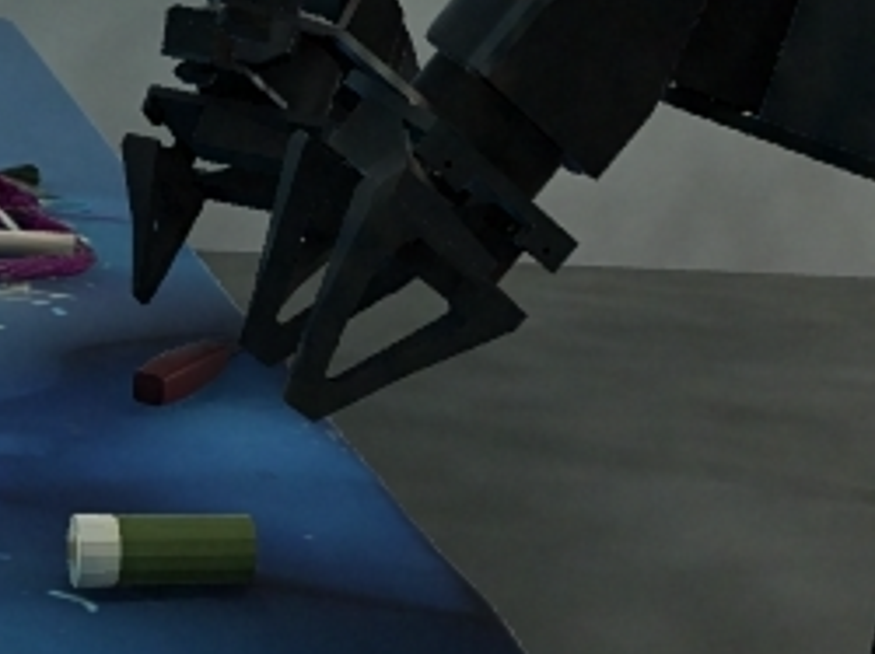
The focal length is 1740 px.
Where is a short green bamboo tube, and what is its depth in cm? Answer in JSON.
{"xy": [173, 550], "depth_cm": 64.2}
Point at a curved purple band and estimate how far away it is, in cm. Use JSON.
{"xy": [22, 271], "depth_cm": 100.2}
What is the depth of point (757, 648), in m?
2.541
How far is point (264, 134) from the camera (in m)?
0.853
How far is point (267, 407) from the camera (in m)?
0.867
